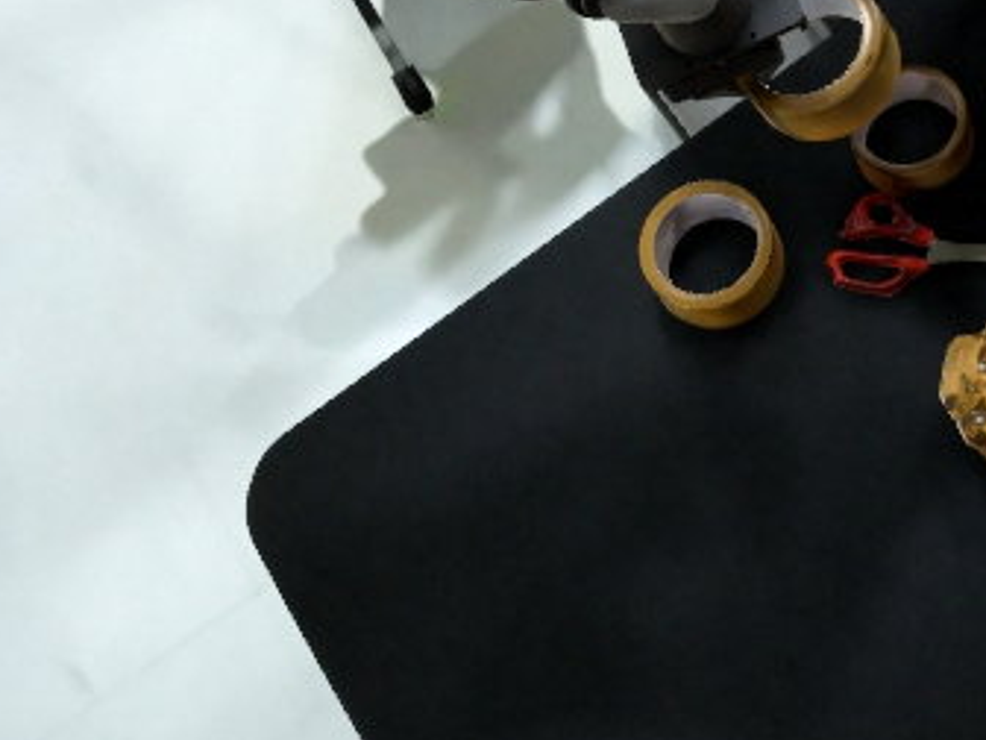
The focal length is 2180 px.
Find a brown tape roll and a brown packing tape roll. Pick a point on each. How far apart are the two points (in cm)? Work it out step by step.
Brown tape roll: at (752, 292), depth ≈ 150.0 cm
Brown packing tape roll: at (917, 183), depth ≈ 150.8 cm
Difference in the image plane ≈ 13.7 cm
Depth difference = 150.8 - 150.0 = 0.8 cm
Distance = √(difference in the image plane² + depth difference²) = √(13.7² + 0.8²) = 13.7 cm
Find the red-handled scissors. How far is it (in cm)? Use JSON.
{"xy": [984, 251], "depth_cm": 149.8}
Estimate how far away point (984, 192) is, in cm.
152.2
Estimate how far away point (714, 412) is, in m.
1.52
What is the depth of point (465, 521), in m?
1.54
